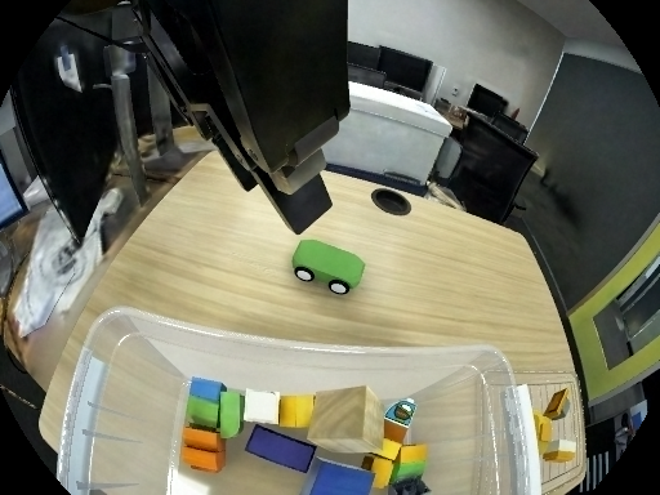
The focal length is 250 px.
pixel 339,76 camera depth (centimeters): 4.4
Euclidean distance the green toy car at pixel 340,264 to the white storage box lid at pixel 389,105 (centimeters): 54.7
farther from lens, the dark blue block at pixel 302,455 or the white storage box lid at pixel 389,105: white storage box lid
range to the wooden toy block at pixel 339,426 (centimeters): 16.2
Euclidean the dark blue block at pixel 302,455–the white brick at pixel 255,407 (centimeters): 6.6
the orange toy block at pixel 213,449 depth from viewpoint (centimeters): 14.8
